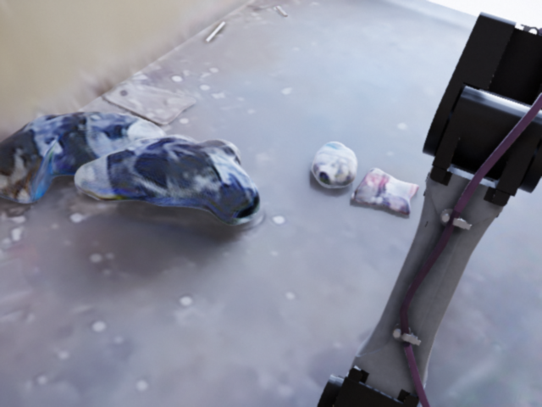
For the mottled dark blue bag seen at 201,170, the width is 10.6 cm.
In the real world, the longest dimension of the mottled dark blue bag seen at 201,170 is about 22.4 cm.
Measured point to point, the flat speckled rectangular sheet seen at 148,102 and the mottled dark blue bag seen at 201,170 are 29.9 cm apart.
